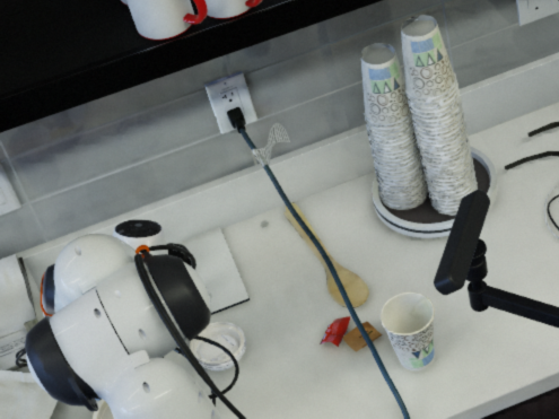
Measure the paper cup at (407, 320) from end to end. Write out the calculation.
Real size ≈ 12.8 cm
Opposite edges: (407, 292), (407, 369)
Size in the image = 369 - 292 = 77 px
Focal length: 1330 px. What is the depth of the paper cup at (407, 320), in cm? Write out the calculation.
Depth = focal length · real size / size in the image = 1330 · 12.8 / 77 = 221.1 cm
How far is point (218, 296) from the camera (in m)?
2.354
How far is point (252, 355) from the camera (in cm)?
225.2
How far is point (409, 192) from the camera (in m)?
2.378
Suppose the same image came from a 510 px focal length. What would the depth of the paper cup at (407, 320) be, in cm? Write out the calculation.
Depth = focal length · real size / size in the image = 510 · 12.8 / 77 = 84.8 cm
